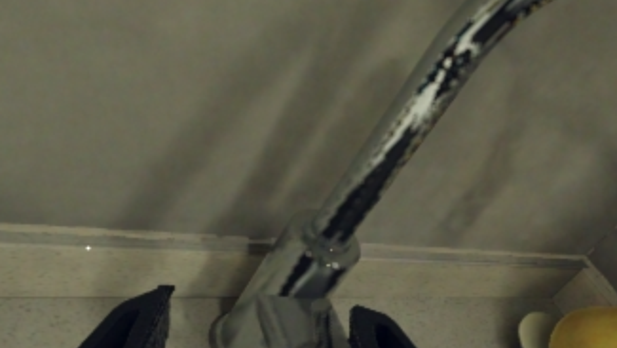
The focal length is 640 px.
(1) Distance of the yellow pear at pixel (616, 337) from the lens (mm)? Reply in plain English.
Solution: Its depth is about 504 millimetres.
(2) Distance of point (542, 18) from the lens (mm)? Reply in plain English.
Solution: Its depth is about 375 millimetres.
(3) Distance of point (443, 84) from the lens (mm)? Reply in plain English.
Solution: Its depth is about 287 millimetres.
